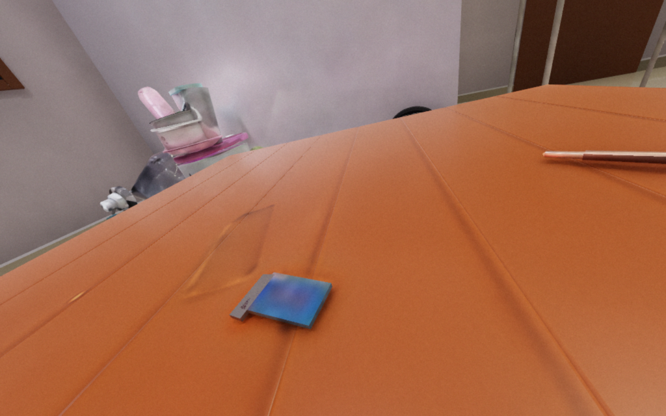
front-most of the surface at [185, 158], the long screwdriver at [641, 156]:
long screwdriver at [641, 156]
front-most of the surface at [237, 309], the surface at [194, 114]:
surface at [237, 309]
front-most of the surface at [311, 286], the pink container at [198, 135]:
surface at [311, 286]
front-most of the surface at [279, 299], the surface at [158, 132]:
surface at [279, 299]
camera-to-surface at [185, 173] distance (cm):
89.2
